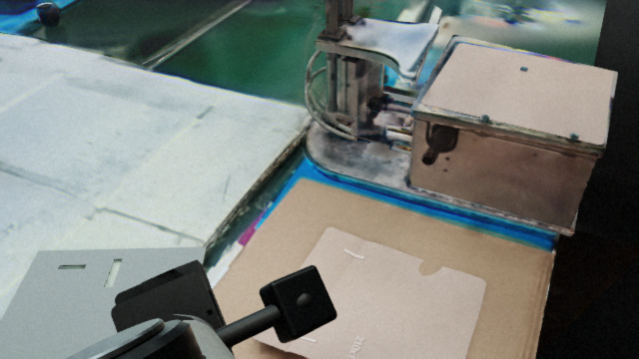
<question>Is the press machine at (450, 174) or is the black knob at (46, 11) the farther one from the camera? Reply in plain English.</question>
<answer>In this photo, of the press machine at (450, 174) and the black knob at (46, 11), the more distant one is the black knob.</answer>
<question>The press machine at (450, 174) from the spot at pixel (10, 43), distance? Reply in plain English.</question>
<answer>As the crow flies, the press machine at (450, 174) to the spot at pixel (10, 43) is 101.1 cm.</answer>
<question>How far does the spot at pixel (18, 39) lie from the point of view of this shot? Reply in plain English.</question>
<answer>The distance between the lens and the spot at pixel (18, 39) is 117.8 cm.</answer>
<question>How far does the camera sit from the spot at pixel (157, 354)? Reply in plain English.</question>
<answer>The spot at pixel (157, 354) has a depth from the camera of 18.8 cm.</answer>
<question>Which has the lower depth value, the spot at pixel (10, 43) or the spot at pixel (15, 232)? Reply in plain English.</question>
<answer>Measured from the camera, the closer of the spot at pixel (10, 43) and the spot at pixel (15, 232) is the spot at pixel (15, 232).</answer>
